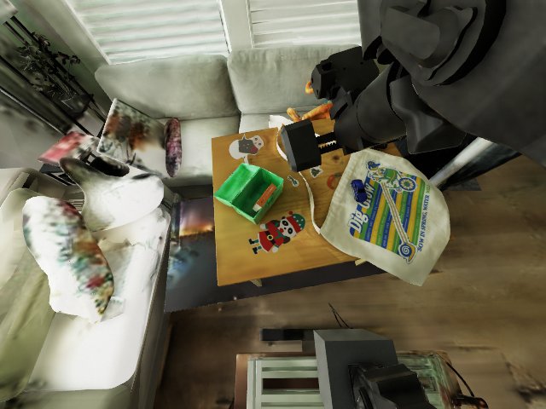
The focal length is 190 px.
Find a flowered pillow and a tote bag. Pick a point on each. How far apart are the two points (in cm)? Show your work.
Flowered pillow: pixel (87, 294), depth ≈ 87.3 cm
Tote bag: pixel (420, 219), depth ≈ 49.8 cm
Offset across the image ≈ 129.5 cm
Depth offset = 87.3 - 49.8 = 37.5 cm
Straight-line distance = sqrt(offset across the image^2 + depth offset^2) = sqrt(129.5^2 + 37.5^2) = 134.8 cm
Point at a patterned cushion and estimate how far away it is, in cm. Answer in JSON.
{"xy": [123, 130], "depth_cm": 109.8}
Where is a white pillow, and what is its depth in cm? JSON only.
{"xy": [132, 204], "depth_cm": 105.4}
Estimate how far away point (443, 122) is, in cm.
11.7
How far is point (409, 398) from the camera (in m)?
0.23
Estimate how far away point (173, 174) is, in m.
1.23
